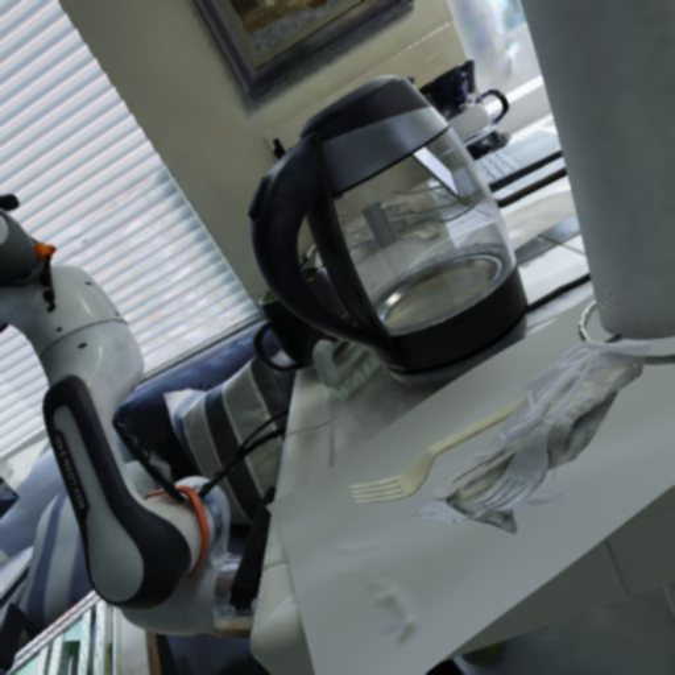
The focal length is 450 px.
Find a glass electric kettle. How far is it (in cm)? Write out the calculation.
Position in the image: (434, 309)
Endpoints: (304, 124), (463, 362)
Apparent size = sqrt((463 - 304)^2 + (362 - 124)^2) = 286 px
Physical size: about 23.0 cm
Distance from the camera = focal length * physical size / apparent size = 450 * 23.0 / 286 = 36.2 cm
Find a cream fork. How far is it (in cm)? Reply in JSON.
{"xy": [417, 475], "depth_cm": 30.8}
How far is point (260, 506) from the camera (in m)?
0.520
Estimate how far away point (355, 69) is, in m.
1.338
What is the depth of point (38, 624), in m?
1.116
